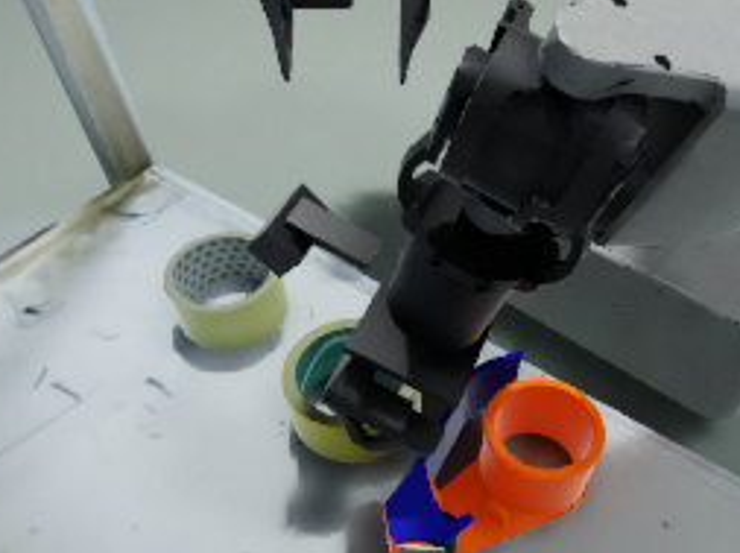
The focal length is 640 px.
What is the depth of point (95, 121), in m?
0.581
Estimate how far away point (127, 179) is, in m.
0.634
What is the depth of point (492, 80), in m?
0.219
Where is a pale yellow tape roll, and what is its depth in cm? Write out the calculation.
Pixel: (188, 273)
Opposite edges: (200, 237), (254, 344)
Span in the image = √((254 − 200)² + (344 − 237)²) = 120 px
True span ≈ 9.9 cm
Distance = focal length × true span ÷ span in the image = 640 × 9.9 ÷ 120 = 52.8 cm
